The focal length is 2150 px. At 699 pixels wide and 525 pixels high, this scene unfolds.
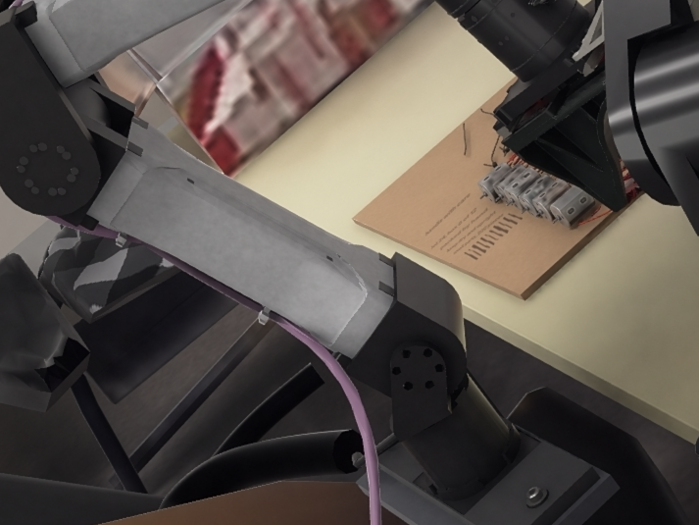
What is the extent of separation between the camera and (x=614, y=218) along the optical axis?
164.6cm

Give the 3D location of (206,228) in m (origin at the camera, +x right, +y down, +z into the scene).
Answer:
(-0.088, -0.021, 1.325)

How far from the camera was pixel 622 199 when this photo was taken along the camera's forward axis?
51.57 inches

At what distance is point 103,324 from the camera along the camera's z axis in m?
2.831

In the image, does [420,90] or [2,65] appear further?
[420,90]

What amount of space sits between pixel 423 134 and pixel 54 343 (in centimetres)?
62.3

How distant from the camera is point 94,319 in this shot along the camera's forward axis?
8.696 ft

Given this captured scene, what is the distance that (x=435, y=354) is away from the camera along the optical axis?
1.345 m

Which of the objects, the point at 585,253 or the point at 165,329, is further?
the point at 165,329

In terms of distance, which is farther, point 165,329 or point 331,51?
point 165,329

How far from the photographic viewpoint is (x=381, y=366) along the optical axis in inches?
53.51

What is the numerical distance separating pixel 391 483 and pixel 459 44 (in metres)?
0.739

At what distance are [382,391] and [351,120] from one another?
81.2 centimetres

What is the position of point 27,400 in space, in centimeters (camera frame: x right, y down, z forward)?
(-37.3, 16.0, 248.5)

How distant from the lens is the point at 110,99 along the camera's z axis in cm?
133.2

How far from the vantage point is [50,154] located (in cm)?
127.7

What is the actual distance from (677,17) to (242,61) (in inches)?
55.76
